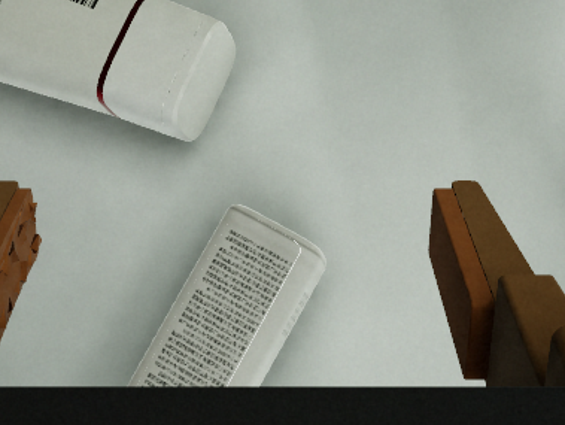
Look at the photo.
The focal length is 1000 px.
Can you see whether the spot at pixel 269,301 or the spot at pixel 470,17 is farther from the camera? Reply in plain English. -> Farther: the spot at pixel 470,17
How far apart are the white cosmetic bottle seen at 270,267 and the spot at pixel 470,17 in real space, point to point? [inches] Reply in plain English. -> Estimated: 4.1 inches.
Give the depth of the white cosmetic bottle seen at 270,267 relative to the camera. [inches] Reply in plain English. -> It's roughly 10.4 inches from the lens.
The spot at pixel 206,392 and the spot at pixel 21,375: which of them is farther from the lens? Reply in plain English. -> The spot at pixel 21,375, I'd say.
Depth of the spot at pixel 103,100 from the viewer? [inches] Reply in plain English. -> The depth is 11.3 inches.
